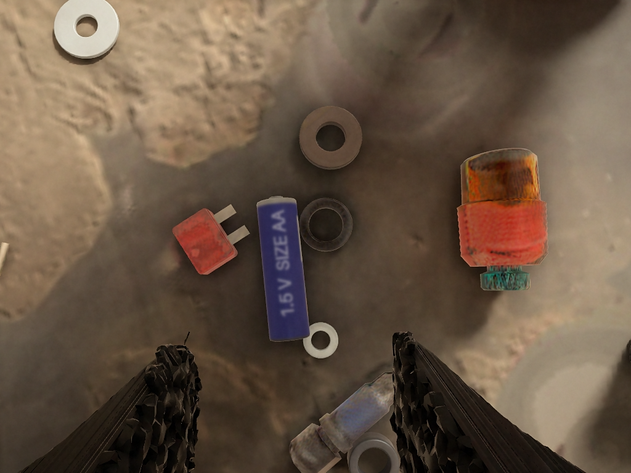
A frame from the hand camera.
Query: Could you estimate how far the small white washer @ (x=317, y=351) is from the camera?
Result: Roughly 19.7 cm.
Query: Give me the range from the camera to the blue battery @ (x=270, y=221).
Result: Roughly 18.9 cm.
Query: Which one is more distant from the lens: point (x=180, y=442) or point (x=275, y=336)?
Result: Point (x=275, y=336).
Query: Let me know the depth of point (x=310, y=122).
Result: Roughly 20.2 cm.
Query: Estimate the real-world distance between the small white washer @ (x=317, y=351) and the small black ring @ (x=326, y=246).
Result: Roughly 4.0 cm.
